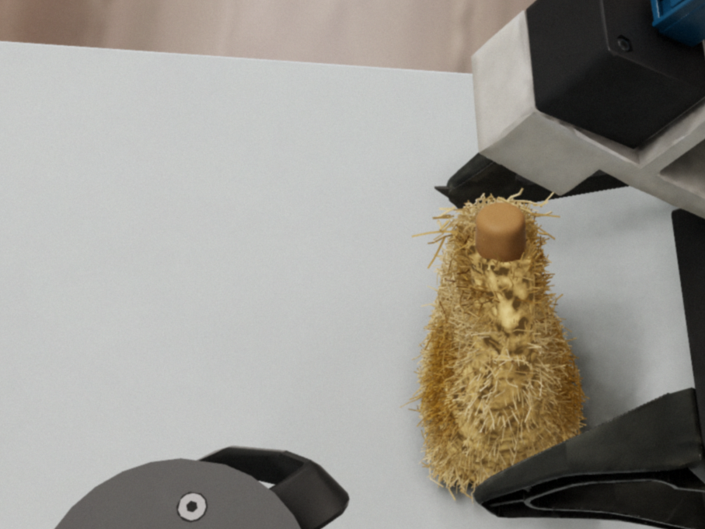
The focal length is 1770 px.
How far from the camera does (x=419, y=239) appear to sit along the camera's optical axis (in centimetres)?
54.6

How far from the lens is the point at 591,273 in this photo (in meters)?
0.536

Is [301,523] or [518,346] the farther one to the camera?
[518,346]

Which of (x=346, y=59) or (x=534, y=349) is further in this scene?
(x=346, y=59)

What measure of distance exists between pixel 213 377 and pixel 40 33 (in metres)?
1.011

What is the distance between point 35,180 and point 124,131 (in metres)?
0.033

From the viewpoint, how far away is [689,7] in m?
0.367

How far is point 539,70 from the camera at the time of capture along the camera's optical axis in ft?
1.253

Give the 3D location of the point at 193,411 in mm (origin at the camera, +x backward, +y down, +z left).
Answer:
(-530, 44, 48)

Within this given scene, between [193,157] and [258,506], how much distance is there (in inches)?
9.31

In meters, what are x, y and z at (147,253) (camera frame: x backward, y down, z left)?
(-0.552, -0.003, 0.064)

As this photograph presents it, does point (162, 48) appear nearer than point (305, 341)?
No

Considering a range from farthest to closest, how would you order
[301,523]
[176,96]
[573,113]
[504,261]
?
[176,96]
[504,261]
[573,113]
[301,523]

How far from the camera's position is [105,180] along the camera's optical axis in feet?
1.848

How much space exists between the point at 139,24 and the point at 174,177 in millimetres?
951

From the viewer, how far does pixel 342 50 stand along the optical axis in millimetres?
1461

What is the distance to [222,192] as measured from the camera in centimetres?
55.8

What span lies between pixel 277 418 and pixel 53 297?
8.2cm

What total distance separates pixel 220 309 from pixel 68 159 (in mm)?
74

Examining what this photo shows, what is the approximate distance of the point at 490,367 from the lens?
46.1cm

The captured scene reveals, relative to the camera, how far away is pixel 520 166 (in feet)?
1.297

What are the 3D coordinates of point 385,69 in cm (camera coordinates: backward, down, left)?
(-57.0, -6.3, -1.1)

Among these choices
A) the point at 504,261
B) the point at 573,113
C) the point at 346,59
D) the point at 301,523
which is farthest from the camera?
the point at 346,59
